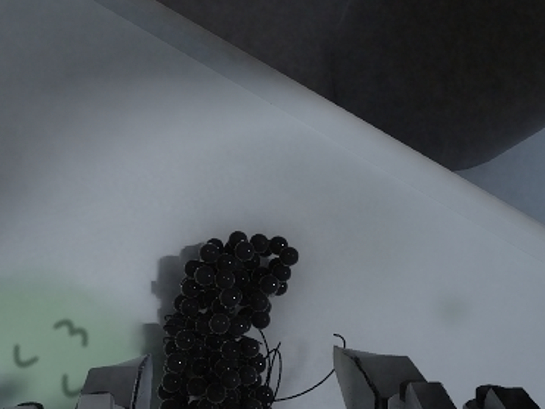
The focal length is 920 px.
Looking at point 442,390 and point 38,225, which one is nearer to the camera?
point 442,390

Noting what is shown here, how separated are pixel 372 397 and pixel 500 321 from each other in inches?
4.80

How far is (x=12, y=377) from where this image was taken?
28.0cm

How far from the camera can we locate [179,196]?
29.2 centimetres

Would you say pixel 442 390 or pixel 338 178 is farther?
pixel 338 178

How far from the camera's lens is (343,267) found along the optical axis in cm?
29.2

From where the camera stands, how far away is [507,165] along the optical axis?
0.562 meters

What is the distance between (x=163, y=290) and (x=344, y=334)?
5.8 cm

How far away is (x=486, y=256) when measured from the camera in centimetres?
29.6

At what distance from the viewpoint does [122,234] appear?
28.9cm

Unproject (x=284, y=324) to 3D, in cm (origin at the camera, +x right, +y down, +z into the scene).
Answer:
(0.4, 3.8, 28.8)

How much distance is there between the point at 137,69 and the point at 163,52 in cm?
1.0

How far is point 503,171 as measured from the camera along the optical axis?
562 mm

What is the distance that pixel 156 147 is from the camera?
0.962ft

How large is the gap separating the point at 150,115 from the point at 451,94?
166mm

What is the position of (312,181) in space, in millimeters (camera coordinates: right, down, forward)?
(12, -7, 295)
